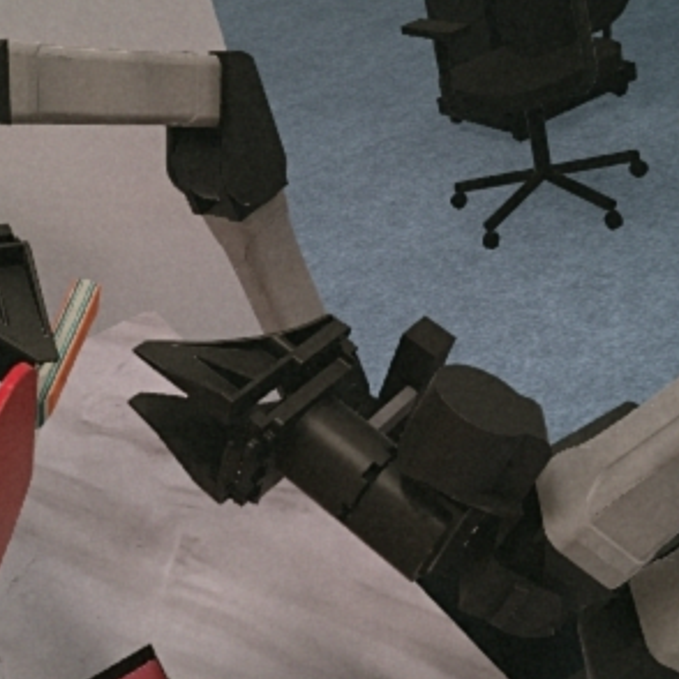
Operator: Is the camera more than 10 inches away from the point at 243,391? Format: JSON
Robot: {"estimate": true}
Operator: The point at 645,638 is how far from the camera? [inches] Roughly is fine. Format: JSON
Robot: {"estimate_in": 22}
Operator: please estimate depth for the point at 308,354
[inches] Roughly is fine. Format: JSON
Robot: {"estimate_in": 22}
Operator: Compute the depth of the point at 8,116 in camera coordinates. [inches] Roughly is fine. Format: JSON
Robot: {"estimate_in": 25}
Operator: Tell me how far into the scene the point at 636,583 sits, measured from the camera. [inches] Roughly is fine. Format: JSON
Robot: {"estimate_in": 23}
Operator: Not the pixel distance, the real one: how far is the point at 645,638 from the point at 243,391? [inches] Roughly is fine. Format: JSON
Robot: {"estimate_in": 11}
